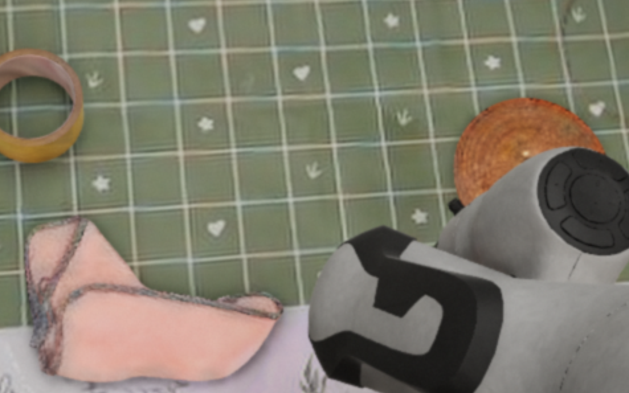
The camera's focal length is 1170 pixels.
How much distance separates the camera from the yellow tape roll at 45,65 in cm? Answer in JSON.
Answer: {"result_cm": 103.5}
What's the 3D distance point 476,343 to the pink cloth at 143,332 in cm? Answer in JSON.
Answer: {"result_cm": 52.7}
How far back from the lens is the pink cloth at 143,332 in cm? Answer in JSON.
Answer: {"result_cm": 99.8}
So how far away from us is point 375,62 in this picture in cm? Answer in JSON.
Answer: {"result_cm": 112.3}
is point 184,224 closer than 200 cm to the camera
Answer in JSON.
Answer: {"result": true}
